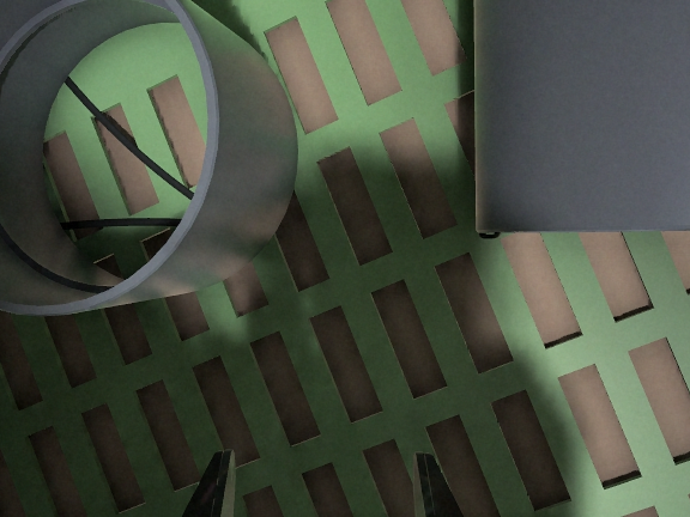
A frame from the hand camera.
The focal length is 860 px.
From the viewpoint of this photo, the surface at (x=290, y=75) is 21.5 centimeters away.
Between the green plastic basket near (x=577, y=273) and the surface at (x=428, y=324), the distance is 3.7 centimeters.
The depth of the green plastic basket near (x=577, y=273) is 20.0 centimeters.
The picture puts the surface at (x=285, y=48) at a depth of 21.5 centimeters.
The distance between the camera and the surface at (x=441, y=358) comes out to 20.6 centimeters.
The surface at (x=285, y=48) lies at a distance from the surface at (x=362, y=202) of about 4.3 centimeters.
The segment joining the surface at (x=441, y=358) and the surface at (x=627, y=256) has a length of 4.9 centimeters.
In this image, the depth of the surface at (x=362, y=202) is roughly 21.2 centimeters.
